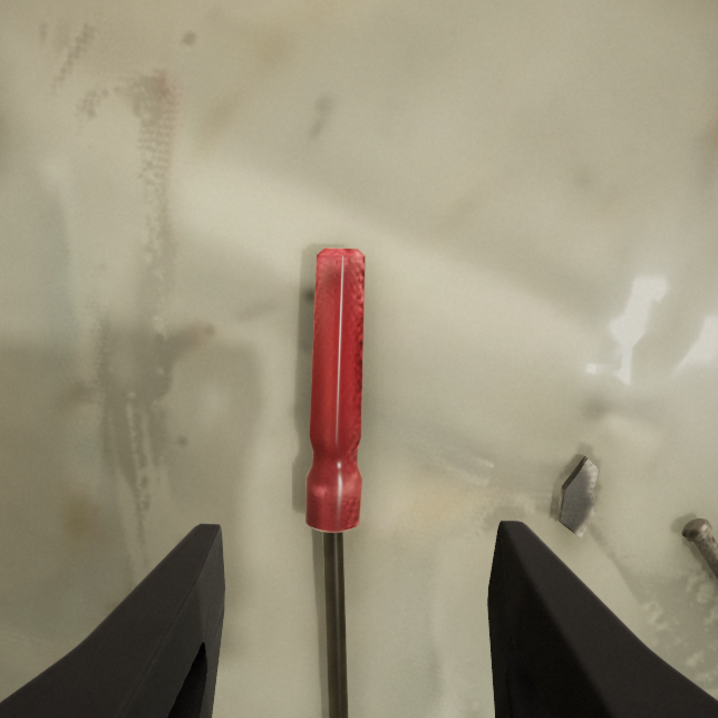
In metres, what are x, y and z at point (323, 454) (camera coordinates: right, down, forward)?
(-0.008, 0.021, 0.195)

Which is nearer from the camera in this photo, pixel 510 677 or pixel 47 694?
pixel 47 694

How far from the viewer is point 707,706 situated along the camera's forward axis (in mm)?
69

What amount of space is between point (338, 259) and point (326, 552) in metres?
0.067

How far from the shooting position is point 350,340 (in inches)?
7.55

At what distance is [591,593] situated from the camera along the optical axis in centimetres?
8.8

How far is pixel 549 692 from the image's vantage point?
83mm

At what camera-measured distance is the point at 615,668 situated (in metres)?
0.074

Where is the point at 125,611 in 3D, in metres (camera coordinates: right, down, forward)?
(-0.023, 0.025, 0.085)

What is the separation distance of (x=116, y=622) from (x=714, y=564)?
0.164 meters

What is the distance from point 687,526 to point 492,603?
0.113m

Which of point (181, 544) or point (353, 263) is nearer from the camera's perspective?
point (181, 544)

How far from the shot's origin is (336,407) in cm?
19.2

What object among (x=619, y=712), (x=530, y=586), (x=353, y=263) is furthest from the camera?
(x=353, y=263)

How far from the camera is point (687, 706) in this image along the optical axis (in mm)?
68

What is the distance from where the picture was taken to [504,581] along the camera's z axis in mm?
105

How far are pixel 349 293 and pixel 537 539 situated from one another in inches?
3.82
